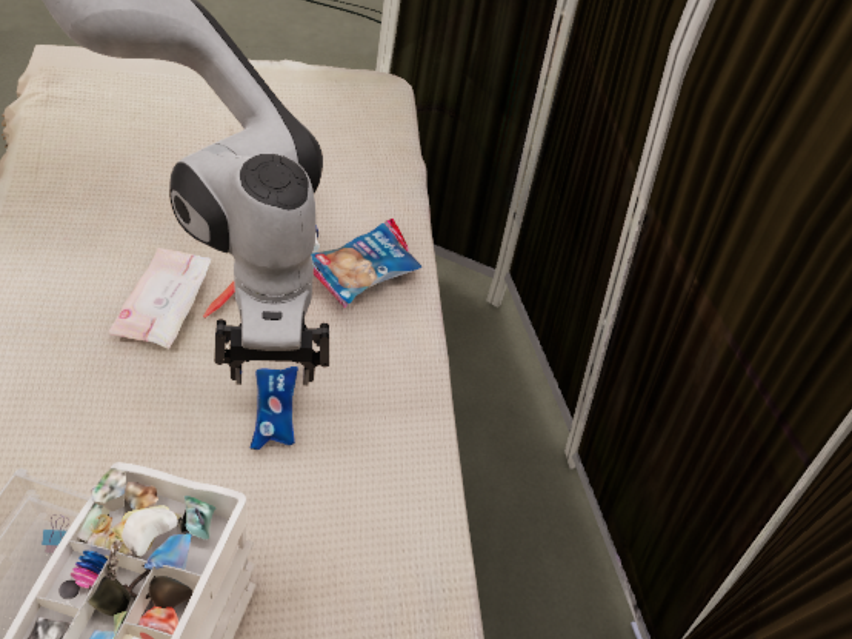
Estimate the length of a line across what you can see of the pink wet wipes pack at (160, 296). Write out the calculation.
Real size ≈ 8.8 cm
Endpoints: (136, 284), (188, 310)
Size in the image = √((188 − 136)² + (310 − 284)²) = 58 px
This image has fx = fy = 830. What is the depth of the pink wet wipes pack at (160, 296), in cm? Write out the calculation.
Distance = focal length × real size / size in the image = 830 × 8.8 / 58 = 125.9 cm
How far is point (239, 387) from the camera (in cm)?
117.2
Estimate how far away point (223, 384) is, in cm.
117.1
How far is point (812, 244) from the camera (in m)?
0.959
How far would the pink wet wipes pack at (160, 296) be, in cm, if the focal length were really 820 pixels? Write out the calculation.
Distance = focal length × real size / size in the image = 820 × 8.8 / 58 = 124.4 cm
